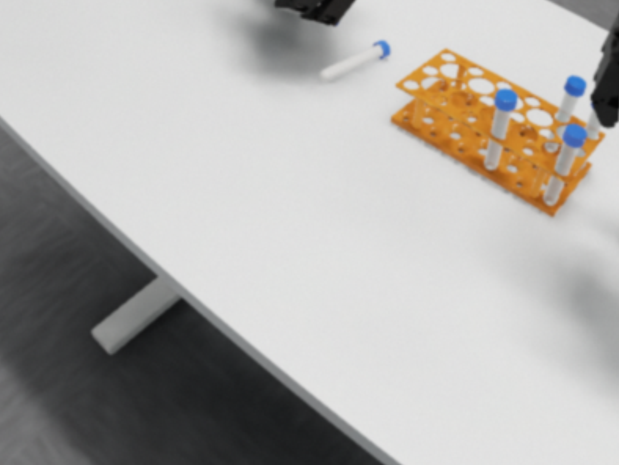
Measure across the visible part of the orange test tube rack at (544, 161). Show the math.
Physical size ≈ 21.8 cm
Edge pixels: (408, 74), (582, 177)
Size in the image = √((582 − 408)² + (177 − 74)²) = 202 px
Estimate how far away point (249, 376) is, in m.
1.32
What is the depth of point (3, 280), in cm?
140.4
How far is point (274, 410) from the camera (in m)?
1.27
